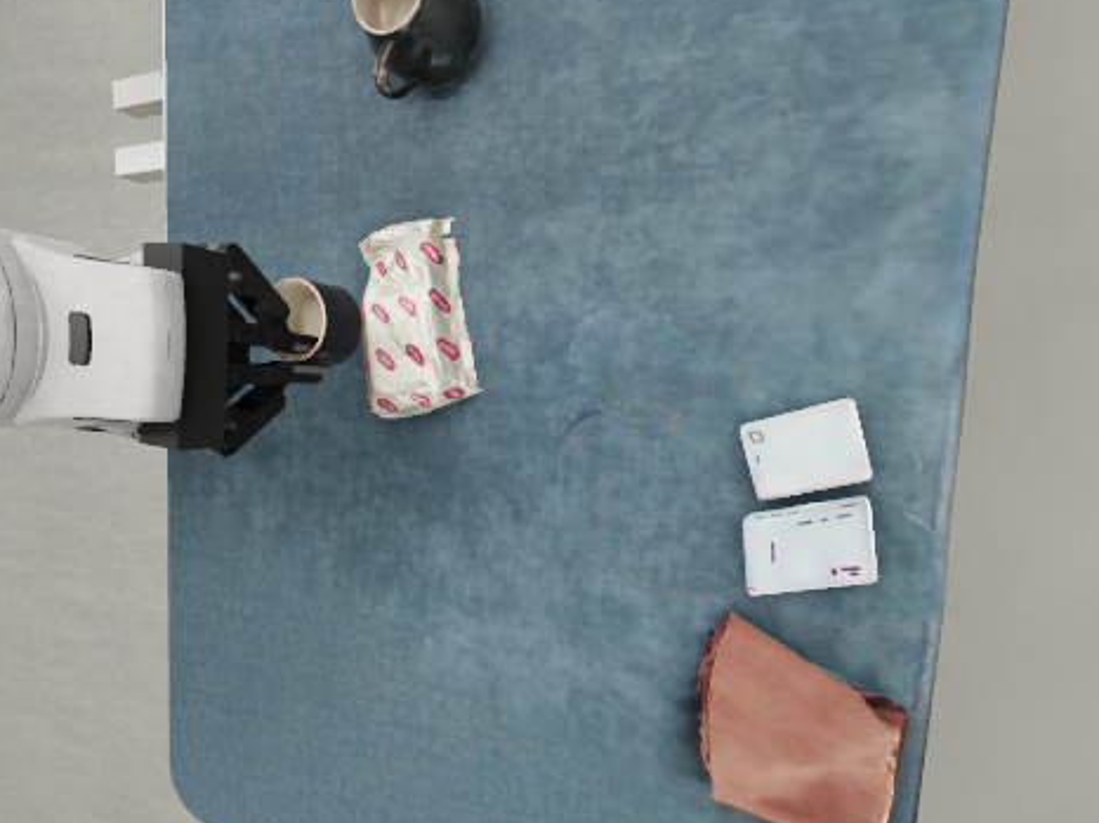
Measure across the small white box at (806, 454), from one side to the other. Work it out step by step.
True size ≈ 5.3 cm
Opposite edges: (795, 410), (815, 490)
Size in pixels = √((815 − 795)² + (490 − 410)²) = 82 px
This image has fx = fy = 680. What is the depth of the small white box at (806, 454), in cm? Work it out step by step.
Depth = focal length × true size / size in pixels = 680 × 5.3 / 82 = 44.0 cm
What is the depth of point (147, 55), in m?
1.673
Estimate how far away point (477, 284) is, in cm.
54.5
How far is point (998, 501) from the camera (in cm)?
104.9
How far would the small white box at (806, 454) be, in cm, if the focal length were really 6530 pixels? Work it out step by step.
Depth = focal length × true size / size in pixels = 6530 × 5.3 / 82 = 422.1 cm
